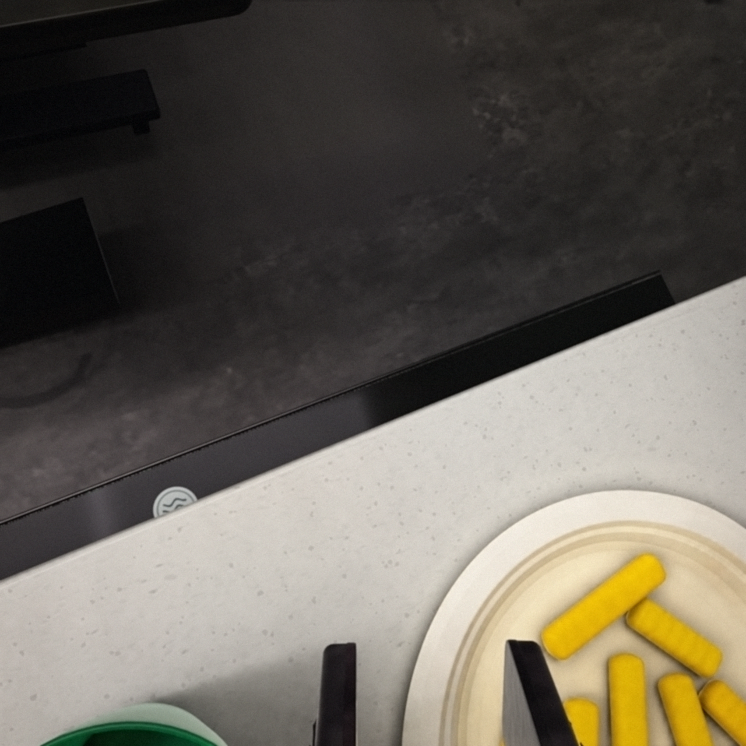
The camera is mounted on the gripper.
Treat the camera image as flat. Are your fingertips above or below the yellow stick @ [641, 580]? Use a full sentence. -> The fingertips appear below the yellow stick @ [641, 580] in the camera image.
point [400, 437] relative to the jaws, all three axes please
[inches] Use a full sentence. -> To bring the fingertips to point [400, 437], the gripper must move 0.0 in left, 0.2 in up and 5.7 in forward.
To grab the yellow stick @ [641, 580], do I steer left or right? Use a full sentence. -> For alignment with the yellow stick @ [641, 580], the direction of travel is right.
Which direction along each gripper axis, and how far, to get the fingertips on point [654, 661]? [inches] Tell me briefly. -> You'd move 3.8 in right, 3.1 in down and 5.0 in forward.
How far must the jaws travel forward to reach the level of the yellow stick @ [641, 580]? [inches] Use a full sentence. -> Only counting the approach direction, the yellow stick @ [641, 580] is forward of the fingertip plane by 5.1 in.
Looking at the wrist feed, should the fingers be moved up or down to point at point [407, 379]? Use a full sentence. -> To point right at point [407, 379], the image-frame shift for the gripper is up.
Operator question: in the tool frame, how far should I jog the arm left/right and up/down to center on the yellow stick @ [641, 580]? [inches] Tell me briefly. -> It's 3.5 in right and 1.8 in down.
